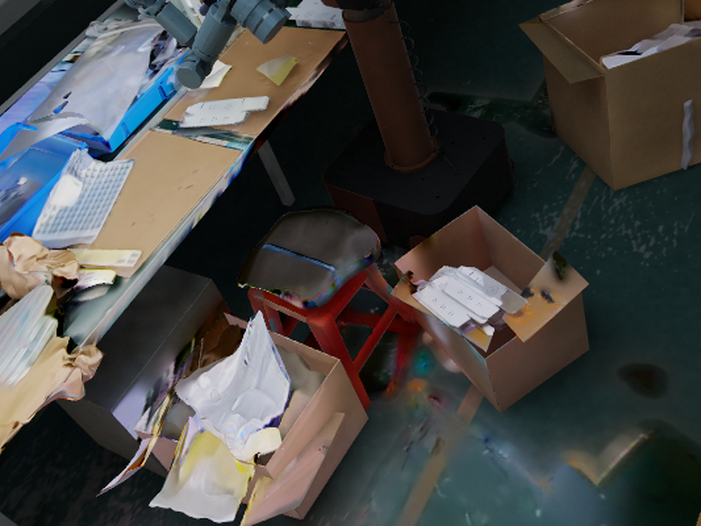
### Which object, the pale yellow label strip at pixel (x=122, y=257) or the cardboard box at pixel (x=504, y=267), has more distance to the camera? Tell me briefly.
I think the cardboard box.

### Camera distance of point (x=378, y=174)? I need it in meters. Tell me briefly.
Somewhere near 2.78 m.

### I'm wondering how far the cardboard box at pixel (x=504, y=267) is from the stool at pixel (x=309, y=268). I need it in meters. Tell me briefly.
About 0.71 m, straight-line.

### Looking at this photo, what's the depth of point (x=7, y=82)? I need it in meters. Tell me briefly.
Estimated at 3.09 m.

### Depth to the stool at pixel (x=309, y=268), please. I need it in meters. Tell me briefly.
2.28 m from the camera.

